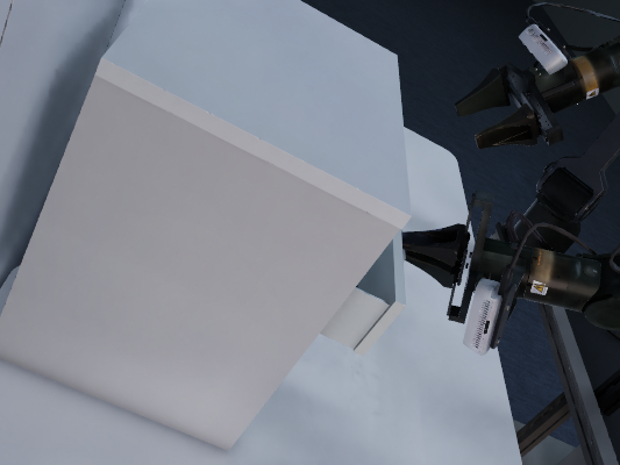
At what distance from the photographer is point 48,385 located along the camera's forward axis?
702 mm

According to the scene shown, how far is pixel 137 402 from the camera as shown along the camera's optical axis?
719mm

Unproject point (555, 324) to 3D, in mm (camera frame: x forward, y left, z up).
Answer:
(1217, -413, -156)

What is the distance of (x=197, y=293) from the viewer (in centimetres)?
63.2

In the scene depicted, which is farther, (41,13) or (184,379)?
(184,379)

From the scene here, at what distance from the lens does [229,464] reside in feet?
2.433

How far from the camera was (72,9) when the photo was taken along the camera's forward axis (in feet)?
1.645

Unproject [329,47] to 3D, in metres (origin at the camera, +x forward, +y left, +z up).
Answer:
(0.762, -0.021, 0.197)

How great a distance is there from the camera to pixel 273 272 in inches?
24.14

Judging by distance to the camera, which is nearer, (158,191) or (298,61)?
(158,191)

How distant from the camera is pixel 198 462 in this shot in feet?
2.377

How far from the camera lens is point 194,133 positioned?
1.778 feet

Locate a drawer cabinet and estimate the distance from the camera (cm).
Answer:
(294, 197), 56.9 cm

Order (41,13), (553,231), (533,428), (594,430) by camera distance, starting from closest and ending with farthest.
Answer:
(41,13) < (594,430) < (553,231) < (533,428)

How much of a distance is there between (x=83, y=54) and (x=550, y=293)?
516mm

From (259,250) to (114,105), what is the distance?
165 millimetres

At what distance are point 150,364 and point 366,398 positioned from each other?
0.336 meters

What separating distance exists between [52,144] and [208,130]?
0.818 ft
